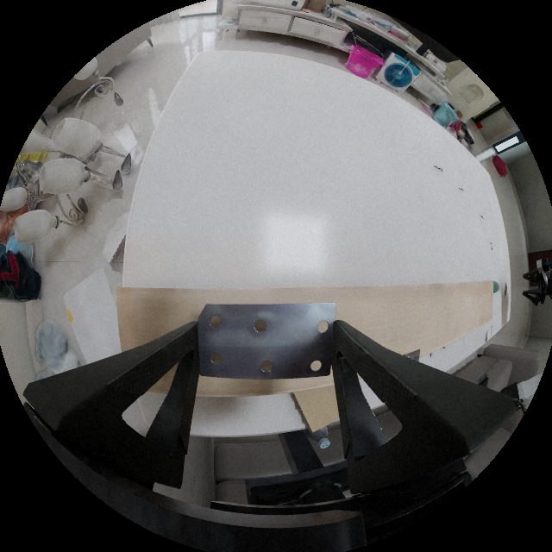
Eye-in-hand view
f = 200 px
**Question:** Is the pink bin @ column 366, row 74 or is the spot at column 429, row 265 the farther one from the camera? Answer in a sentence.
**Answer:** Of the pink bin @ column 366, row 74 and the spot at column 429, row 265, the one with the larger depth is the pink bin @ column 366, row 74.

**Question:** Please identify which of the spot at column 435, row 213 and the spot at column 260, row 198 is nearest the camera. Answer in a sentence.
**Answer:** In this photo, of the spot at column 435, row 213 and the spot at column 260, row 198, the one closer to the camera is the spot at column 260, row 198.

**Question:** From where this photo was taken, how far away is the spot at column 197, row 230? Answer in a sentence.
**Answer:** The spot at column 197, row 230 is at a depth of 7.3 inches.

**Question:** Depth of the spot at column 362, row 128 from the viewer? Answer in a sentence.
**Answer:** The spot at column 362, row 128 is at a depth of 9.5 inches.

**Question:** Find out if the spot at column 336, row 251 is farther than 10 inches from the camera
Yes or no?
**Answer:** No

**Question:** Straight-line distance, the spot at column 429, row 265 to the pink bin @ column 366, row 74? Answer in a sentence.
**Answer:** The real-world distance between the spot at column 429, row 265 and the pink bin @ column 366, row 74 is approximately 69.7 inches.

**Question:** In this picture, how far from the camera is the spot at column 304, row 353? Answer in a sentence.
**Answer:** The depth of the spot at column 304, row 353 is 3.3 inches.

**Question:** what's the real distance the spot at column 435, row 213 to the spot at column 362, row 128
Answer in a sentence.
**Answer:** The segment joining the spot at column 435, row 213 and the spot at column 362, row 128 has a length of 7.9 inches.

